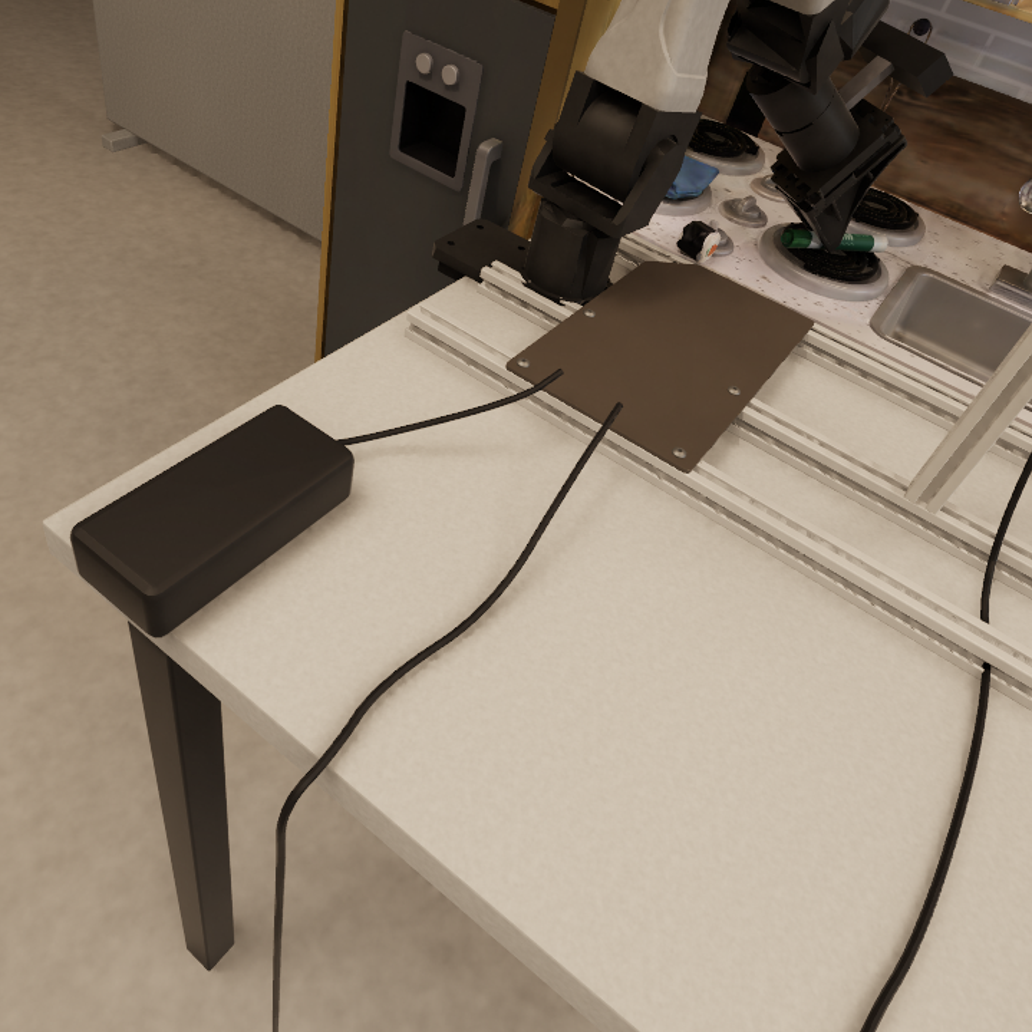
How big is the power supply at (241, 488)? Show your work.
True span ≈ 13.0 cm
Edge pixels: (102, 594), (319, 429)
Span in pixels = √((319 − 102)² + (594 − 429)²) = 273 px
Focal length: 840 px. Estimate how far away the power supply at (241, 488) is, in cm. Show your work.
Depth = focal length × true span ÷ span in pixels = 840 × 13.0 ÷ 273 = 40.0 cm
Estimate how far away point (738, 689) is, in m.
0.407
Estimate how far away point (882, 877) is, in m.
0.351
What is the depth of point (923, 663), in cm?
43.9
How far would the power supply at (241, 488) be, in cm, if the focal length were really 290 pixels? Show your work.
Depth = focal length × true span ÷ span in pixels = 290 × 13.0 ÷ 273 = 13.8 cm
